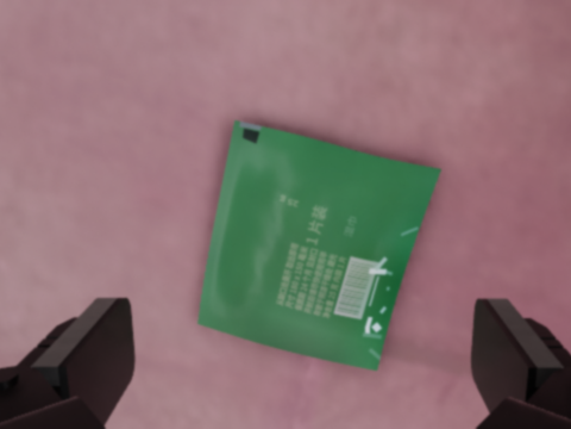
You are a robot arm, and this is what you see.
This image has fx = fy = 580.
the green flat packet @ (312, 261) camera depth (cm) ... 24.5
line length the green flat packet @ (312, 261) to the point at (51, 409) (cm) ... 16.6
camera range to the point at (286, 312) (cm) ... 25.4
measured depth of the point at (51, 409) (cm) ... 8.6
farther object (the point at (108, 311) | the point at (237, 284)) ... point at (237, 284)
the point at (414, 196) vs the point at (54, 346) farther ... point at (414, 196)
